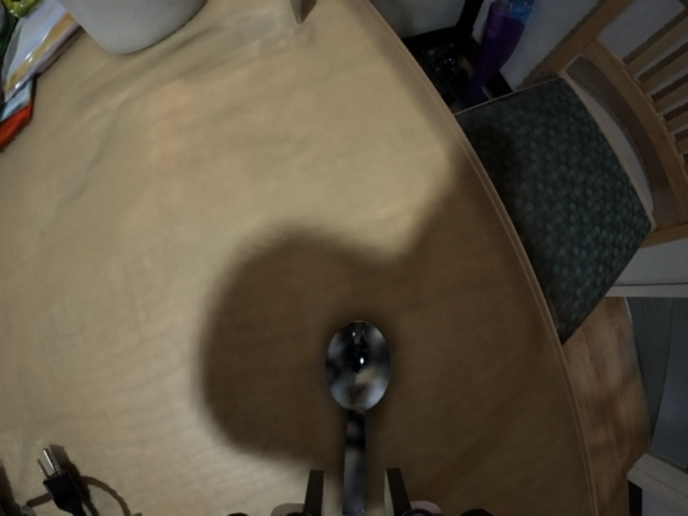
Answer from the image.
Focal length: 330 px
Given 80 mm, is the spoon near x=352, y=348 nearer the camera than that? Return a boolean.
False
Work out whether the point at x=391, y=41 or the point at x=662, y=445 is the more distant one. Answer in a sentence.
Of the point at x=391, y=41 and the point at x=662, y=445, the one with the larger depth is the point at x=662, y=445.
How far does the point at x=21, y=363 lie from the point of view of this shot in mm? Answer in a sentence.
The camera depth at the point at x=21, y=363 is 158 mm.
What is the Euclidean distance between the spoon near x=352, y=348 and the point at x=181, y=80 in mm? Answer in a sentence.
The spoon near x=352, y=348 and the point at x=181, y=80 sit about 192 mm from each other.
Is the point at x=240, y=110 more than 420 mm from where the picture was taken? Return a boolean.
False
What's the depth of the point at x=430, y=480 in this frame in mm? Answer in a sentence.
Looking through the camera, the point at x=430, y=480 is about 155 mm away.
